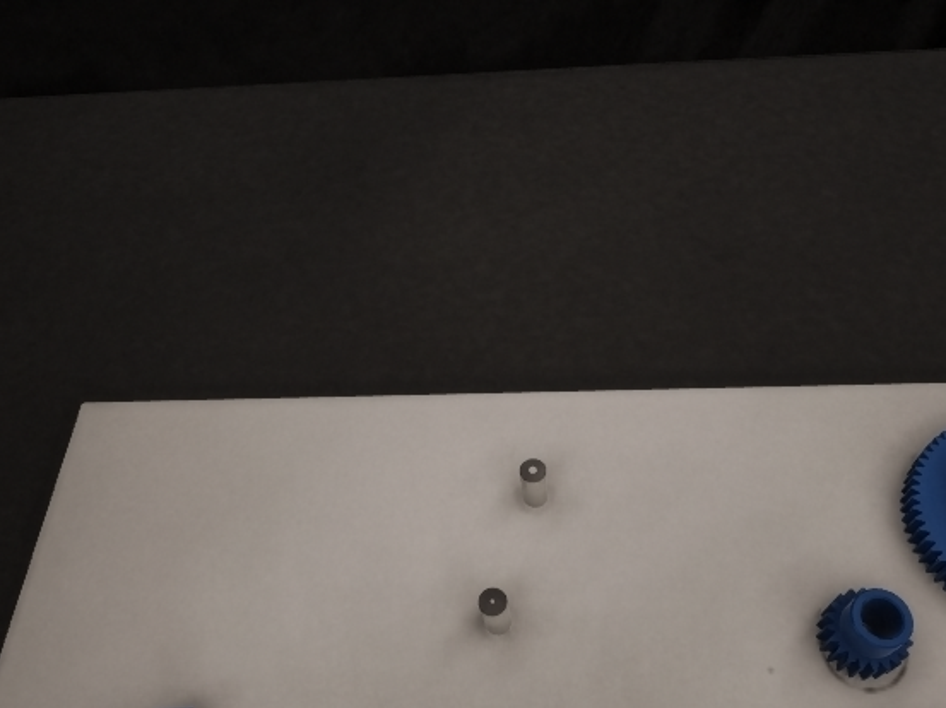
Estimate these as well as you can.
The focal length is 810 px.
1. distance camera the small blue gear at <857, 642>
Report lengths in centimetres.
20.7 cm
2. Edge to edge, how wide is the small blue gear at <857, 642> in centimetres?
2.4 cm
